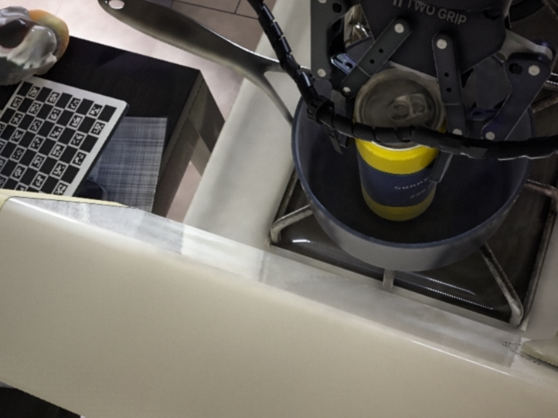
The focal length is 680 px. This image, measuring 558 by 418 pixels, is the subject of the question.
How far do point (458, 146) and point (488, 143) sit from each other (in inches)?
0.62

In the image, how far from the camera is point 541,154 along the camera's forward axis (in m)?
0.356

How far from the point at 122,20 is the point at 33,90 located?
0.393 meters

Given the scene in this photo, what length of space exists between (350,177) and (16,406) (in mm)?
463

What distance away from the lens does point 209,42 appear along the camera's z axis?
49.0 centimetres

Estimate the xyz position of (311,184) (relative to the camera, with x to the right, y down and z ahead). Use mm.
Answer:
(26, -20, 545)

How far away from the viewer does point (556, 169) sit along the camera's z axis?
22.35 inches

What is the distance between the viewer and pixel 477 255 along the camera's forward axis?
1.872 ft

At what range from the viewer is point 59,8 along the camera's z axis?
1.876 m

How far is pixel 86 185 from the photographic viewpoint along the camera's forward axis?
2.600 ft

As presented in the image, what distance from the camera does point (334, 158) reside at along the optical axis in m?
0.555

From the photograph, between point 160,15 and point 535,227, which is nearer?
point 160,15

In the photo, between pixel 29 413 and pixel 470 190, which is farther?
pixel 29 413

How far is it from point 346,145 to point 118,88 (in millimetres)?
487

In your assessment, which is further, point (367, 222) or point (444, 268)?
point (444, 268)

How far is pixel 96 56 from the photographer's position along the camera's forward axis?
2.858ft

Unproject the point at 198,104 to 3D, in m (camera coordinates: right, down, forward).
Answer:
(-0.103, -0.134, 0.868)
